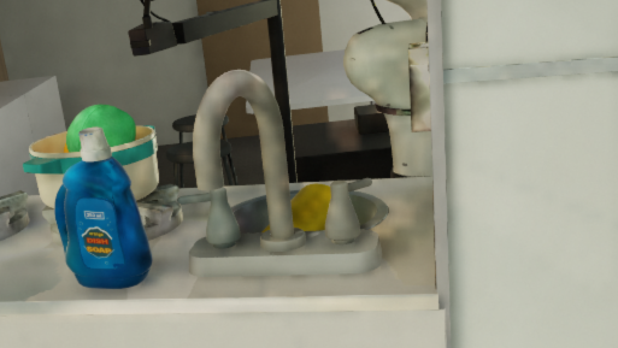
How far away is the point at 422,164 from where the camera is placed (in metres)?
1.34

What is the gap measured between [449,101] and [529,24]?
0.224ft

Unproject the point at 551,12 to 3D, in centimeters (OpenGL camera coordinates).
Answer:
(15.2, 10.1, -52.8)

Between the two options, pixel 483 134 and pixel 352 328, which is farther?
pixel 352 328

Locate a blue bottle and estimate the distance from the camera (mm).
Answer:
[111, 236], 614 mm

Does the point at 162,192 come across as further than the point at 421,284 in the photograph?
Yes

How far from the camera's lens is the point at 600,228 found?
56.1 cm

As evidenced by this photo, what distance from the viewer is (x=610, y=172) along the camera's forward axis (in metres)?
0.55

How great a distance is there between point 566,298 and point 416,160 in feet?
2.53

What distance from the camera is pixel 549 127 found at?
547mm

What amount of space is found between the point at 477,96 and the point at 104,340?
33.9cm

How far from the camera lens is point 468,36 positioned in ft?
1.76

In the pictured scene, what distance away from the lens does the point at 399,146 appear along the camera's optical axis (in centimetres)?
135.2

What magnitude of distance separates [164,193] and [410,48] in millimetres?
280

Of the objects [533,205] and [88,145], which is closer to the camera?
[533,205]

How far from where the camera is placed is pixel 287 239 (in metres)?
0.64

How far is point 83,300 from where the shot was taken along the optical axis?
0.62 metres

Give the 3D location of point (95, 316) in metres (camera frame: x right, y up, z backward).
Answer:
(-0.168, -0.112, -0.621)
